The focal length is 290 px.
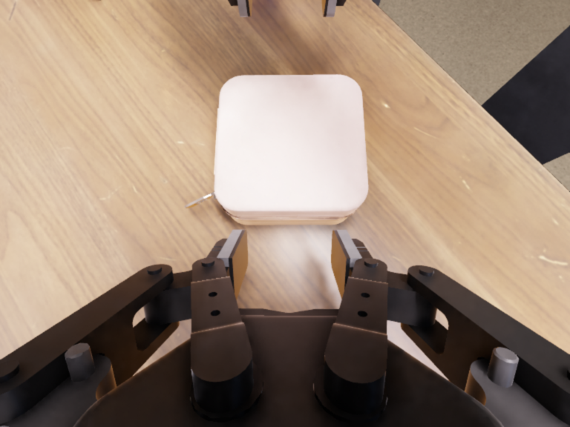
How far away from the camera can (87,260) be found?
22.3cm

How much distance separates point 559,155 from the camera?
45.3 centimetres

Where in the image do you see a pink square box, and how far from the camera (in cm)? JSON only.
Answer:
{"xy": [279, 157], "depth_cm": 18.5}

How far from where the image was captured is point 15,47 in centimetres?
26.8

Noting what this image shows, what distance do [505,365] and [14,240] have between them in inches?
12.14

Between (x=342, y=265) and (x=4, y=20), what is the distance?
1.265 feet

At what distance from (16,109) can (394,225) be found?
0.336m

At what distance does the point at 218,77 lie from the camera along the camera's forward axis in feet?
0.847

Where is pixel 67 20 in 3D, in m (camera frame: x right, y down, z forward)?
(-0.205, -0.183, 0.274)

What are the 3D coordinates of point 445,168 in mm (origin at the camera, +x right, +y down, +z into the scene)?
(131, -37, 237)

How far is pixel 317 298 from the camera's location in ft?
0.706

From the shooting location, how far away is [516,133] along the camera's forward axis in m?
0.488

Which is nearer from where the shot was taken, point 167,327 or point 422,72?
point 167,327

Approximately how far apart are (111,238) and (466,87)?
4.819ft

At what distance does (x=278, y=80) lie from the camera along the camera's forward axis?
198 mm

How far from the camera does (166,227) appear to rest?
0.228 metres

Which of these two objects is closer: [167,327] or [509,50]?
[167,327]

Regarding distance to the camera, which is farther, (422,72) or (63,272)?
(422,72)
